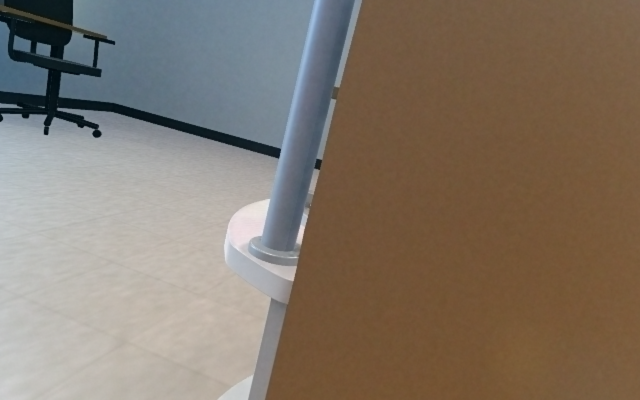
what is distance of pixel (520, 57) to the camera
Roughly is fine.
~21 cm
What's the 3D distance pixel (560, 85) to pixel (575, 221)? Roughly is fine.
~6 cm
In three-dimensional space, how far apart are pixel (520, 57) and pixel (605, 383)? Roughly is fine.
~16 cm
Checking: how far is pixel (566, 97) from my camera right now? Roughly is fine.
~21 cm
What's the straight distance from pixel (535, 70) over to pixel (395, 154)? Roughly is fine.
~8 cm
